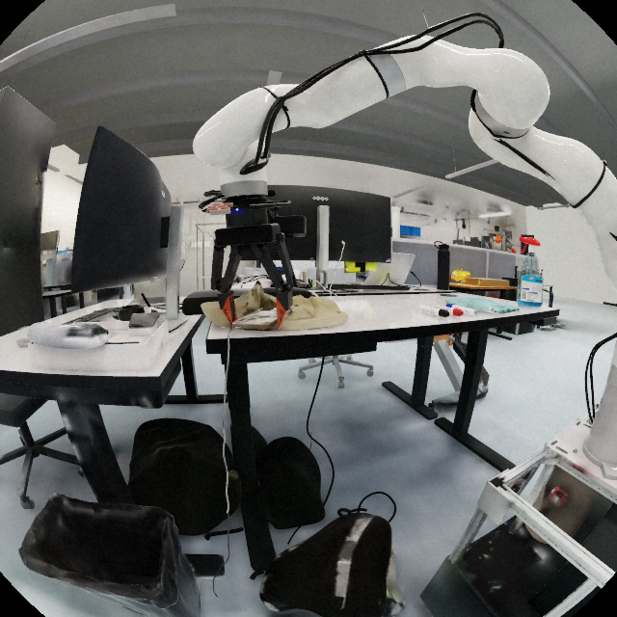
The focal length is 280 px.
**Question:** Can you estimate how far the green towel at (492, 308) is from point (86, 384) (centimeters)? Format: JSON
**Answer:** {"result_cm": 102.8}

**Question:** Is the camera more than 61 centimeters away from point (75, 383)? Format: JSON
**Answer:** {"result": false}

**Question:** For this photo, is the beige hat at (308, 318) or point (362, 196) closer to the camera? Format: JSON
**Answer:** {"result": "beige hat at (308, 318)"}

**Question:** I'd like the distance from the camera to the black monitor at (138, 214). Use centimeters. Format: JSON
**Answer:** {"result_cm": 60.9}

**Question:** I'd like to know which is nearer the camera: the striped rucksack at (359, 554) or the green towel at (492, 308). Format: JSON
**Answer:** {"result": "striped rucksack"}

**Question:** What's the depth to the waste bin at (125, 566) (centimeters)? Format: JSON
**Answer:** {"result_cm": 41.8}

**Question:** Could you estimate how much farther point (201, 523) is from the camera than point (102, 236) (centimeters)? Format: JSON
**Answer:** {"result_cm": 22.6}

